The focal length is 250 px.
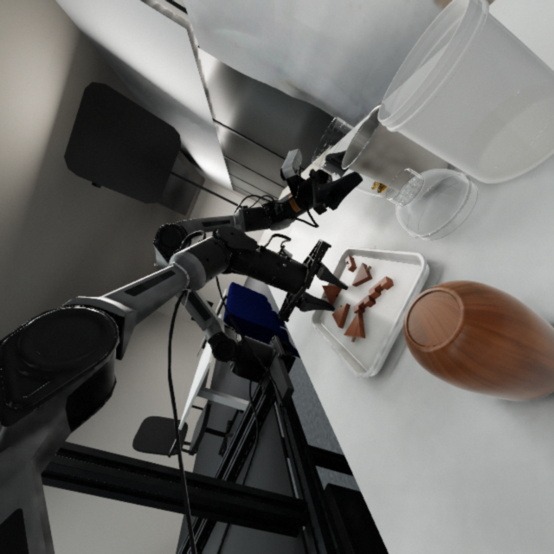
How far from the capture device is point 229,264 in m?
0.402

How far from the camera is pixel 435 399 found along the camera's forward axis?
0.229m

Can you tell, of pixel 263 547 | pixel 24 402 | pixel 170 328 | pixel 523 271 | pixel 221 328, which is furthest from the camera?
pixel 221 328

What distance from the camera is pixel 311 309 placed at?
45.5 cm

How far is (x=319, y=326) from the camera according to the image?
48.5 centimetres

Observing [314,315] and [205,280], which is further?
[314,315]

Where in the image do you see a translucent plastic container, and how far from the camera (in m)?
[465,78], 0.192 m

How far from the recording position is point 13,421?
143 mm

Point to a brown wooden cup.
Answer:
[484, 319]

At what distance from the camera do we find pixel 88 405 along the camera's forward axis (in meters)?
0.213

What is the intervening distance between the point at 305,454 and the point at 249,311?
0.693 meters

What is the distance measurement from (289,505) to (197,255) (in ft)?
1.265

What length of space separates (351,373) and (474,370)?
0.736 ft

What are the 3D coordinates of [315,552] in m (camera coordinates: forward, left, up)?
(0.317, -0.049, -0.353)

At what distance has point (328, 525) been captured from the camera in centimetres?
34.0

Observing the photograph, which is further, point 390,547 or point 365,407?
point 365,407

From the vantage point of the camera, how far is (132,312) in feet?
0.790

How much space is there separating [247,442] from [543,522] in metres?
0.607

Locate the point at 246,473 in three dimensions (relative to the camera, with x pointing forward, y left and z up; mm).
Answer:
(584, 73, -465)

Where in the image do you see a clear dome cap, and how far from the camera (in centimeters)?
(431, 210), 27.9 centimeters
